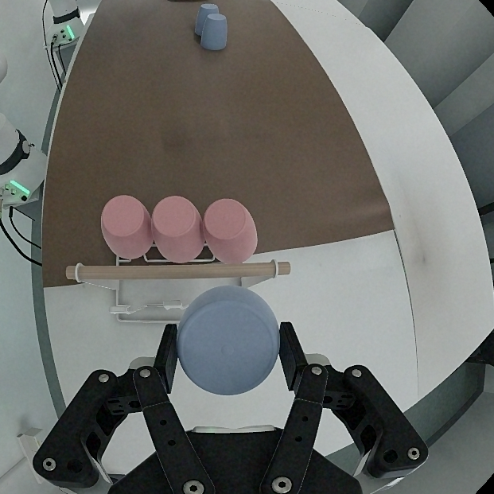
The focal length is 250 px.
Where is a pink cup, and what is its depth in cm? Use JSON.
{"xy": [239, 230], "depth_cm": 28.5}
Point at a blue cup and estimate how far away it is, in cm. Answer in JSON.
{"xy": [217, 347], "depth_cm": 11.9}
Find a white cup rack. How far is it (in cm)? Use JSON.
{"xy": [95, 276], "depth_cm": 23.5}
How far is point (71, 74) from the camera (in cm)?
50.9
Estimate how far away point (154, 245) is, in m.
0.421
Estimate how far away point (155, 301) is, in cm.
41.1
